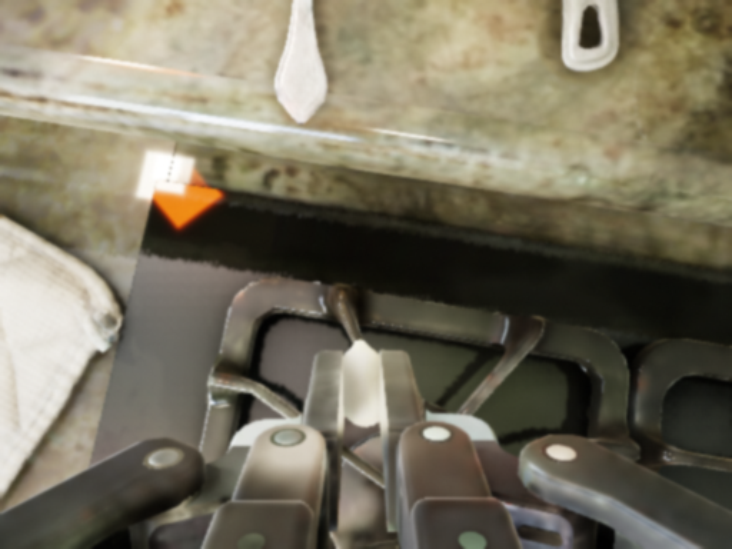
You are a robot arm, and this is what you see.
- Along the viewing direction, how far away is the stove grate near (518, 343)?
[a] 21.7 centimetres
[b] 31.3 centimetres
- b
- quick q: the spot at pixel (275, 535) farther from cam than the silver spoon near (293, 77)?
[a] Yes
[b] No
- b
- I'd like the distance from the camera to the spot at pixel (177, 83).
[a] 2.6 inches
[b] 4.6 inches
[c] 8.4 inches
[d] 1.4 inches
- c
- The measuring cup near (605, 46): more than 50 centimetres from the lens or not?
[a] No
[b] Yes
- a
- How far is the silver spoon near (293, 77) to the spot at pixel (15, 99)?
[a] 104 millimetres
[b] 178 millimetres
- a
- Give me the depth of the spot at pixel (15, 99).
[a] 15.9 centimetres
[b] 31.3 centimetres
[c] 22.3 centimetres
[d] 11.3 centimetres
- c
